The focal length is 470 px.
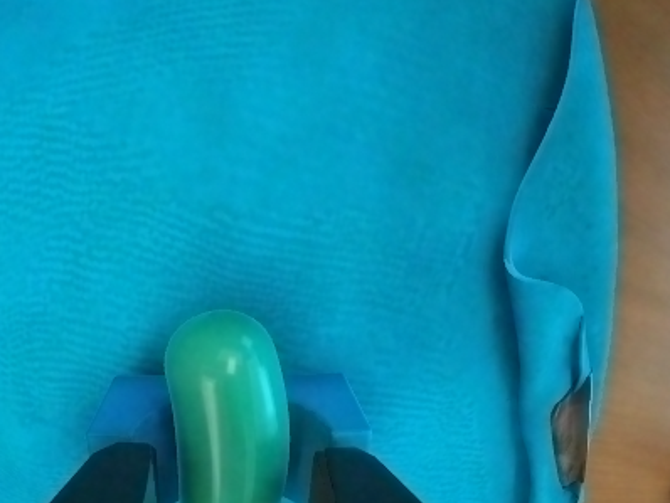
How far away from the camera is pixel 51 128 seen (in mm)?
92

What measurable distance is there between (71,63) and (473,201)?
103mm

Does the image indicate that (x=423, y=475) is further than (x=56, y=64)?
Yes

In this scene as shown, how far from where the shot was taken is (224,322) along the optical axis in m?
0.082

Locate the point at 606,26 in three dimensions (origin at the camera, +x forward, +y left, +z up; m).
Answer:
(0.122, -0.091, 0.071)

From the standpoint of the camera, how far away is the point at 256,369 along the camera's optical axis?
8.0 cm

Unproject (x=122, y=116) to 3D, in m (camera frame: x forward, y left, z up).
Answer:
(0.095, 0.047, 0.032)

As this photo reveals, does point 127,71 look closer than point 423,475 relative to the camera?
Yes

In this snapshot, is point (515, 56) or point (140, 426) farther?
point (515, 56)

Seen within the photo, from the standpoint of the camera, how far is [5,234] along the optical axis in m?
0.094

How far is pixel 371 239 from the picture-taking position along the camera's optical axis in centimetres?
11.2

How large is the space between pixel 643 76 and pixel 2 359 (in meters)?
0.214

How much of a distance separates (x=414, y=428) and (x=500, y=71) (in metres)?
0.100

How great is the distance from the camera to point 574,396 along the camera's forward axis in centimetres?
12.5

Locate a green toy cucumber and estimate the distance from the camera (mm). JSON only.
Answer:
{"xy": [239, 392], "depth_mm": 78}

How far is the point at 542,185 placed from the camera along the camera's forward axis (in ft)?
0.388

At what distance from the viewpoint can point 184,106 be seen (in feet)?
0.325

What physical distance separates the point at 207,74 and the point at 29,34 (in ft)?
0.149
